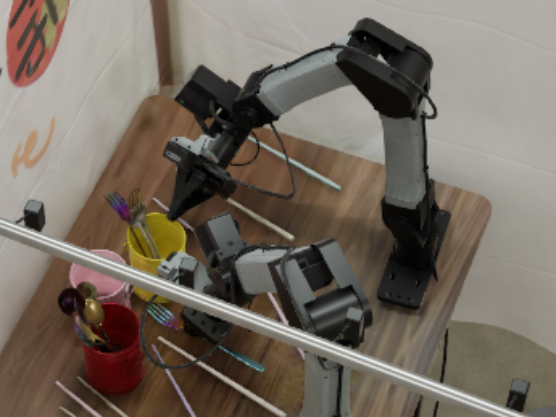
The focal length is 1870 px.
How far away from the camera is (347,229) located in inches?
116.88

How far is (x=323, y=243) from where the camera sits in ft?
7.817

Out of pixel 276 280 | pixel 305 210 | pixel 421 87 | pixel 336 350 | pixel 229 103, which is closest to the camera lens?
pixel 336 350

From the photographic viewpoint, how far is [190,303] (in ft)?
5.504

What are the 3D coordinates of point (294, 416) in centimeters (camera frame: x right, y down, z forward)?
(2.4, 30.5, 273.9)

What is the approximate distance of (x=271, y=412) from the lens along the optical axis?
2.741 m

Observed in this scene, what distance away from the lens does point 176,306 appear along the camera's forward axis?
2.858 meters

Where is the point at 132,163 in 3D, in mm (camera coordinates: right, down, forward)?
(-236, -74, 3039)

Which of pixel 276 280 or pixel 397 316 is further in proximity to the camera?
pixel 397 316

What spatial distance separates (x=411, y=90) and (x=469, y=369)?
47.96 inches

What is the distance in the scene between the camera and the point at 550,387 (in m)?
3.689

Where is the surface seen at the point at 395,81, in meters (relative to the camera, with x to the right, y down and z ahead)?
(0.163, -0.176, 2.598)

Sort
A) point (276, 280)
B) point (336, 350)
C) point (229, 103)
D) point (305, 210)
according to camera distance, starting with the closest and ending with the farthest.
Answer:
point (336, 350) < point (276, 280) < point (229, 103) < point (305, 210)

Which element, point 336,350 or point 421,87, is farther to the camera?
point 421,87

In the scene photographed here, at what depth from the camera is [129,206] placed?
9.161 ft

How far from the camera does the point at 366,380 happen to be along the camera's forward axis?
2.785m

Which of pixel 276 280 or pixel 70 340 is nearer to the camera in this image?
pixel 276 280

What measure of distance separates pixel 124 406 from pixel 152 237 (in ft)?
0.870

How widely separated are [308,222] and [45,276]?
42.6 centimetres

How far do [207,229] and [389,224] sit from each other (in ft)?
1.023

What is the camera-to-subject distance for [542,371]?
146.16 inches

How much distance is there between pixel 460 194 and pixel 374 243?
0.178m

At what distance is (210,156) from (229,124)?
0.056 meters
